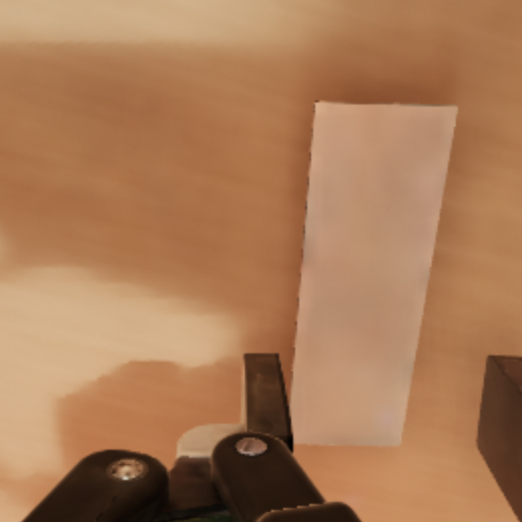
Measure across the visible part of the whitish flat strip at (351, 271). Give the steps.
Physical span ~ 2.8 cm
Opposite edges: (301, 267), (429, 278)
Span in the image = sqrt((429 - 301)**2 + (278 - 267)**2) = 128 px
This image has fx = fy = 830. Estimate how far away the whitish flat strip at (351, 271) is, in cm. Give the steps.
Depth = focal length * physical span / span in the image = 830 * 2.8 / 128 = 18.2 cm
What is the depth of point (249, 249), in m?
0.176
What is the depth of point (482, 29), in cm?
15.4
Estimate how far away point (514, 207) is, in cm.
17.2
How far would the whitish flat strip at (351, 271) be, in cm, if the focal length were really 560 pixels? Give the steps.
Depth = focal length * physical span / span in the image = 560 * 2.8 / 128 = 12.2 cm
